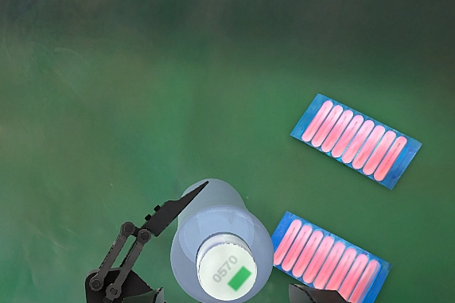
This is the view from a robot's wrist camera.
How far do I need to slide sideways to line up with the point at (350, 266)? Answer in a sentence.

The sideways correction needed to align the end effector with the point at (350, 266) is 133 mm right.

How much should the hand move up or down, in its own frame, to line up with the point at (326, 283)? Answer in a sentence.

In the tool frame, the vertical correction needed to align with the point at (326, 283) is 66 mm down.

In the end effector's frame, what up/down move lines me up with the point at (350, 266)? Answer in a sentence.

In the end effector's frame, the vertical correction needed to align with the point at (350, 266) is 49 mm down.

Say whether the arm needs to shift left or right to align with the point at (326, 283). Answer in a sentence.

To center on the point at (326, 283), the arm must translate right.

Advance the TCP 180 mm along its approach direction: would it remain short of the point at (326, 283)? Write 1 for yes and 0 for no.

1

